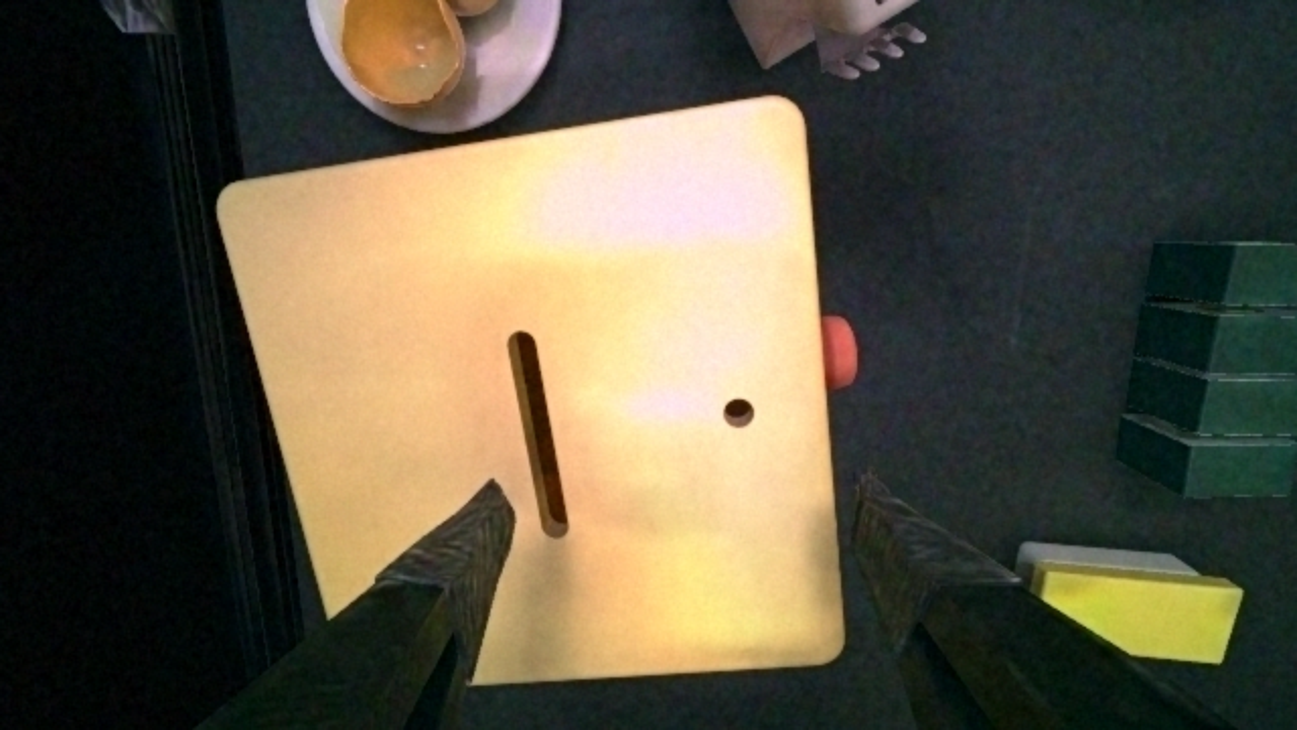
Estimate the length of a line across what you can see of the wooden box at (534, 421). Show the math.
Physical size ≈ 17.1 cm
Edge pixels: (284, 462), (856, 370)
Apparent size = √((856 − 284)² + (462 − 370)²) = 579 px
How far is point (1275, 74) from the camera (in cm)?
22.0
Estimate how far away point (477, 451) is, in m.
0.160
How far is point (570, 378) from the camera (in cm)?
15.4
